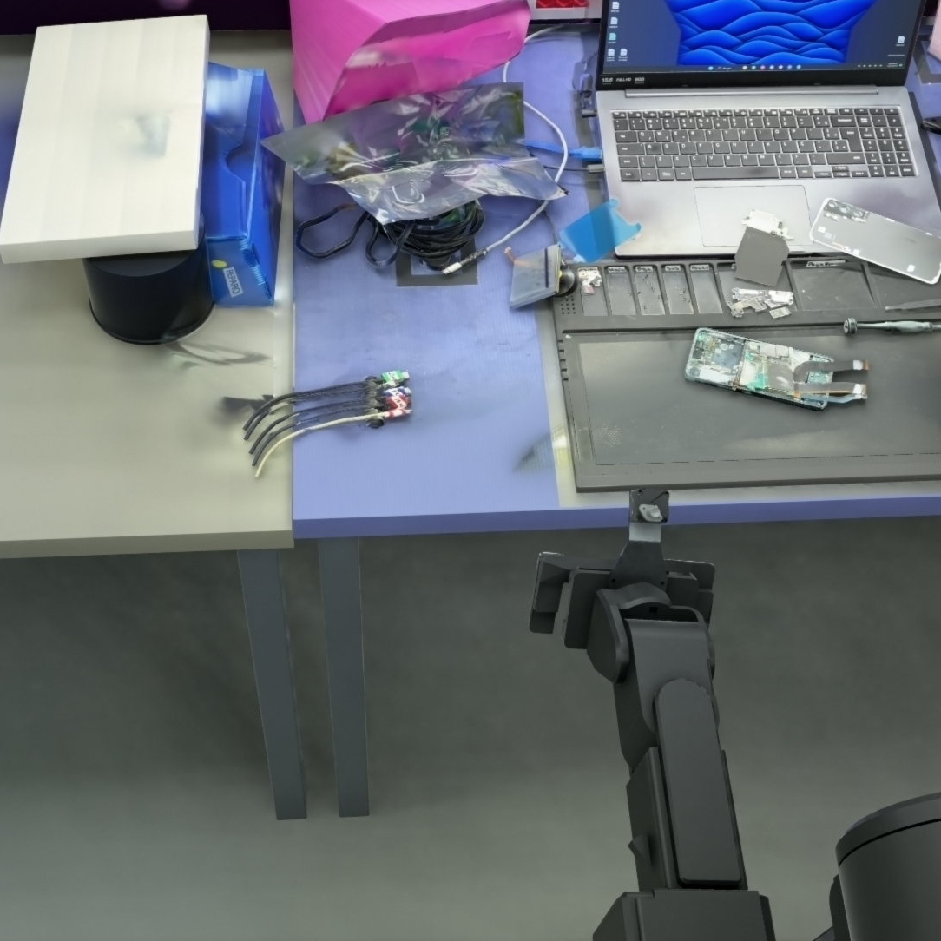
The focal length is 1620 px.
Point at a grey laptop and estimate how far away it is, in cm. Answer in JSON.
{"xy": [772, 53], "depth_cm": 182.8}
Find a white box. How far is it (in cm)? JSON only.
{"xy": [141, 77], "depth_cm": 173.9}
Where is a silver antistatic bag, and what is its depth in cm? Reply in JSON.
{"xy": [402, 180], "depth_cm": 168.6}
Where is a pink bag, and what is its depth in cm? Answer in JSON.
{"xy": [417, 22], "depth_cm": 167.0}
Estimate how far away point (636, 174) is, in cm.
178.0
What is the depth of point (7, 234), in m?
1.57
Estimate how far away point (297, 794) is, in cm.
204.6
